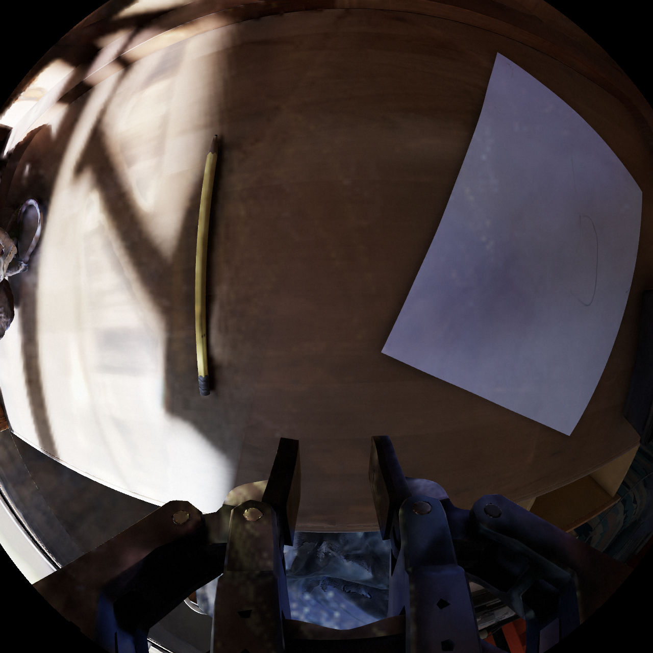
Looking through the camera, the yellow pencil near (199, 278) is about 15.2 cm away.
The distance separating the yellow pencil near (199, 278) and the surface at (508, 93) is roughly 26.9 cm.
The surface at (585, 222) appears at a camera distance of 13.3 cm.
The surface at (515, 243) is at a depth of 14.2 cm.
The surface at (517, 166) is at a depth of 13.2 cm.
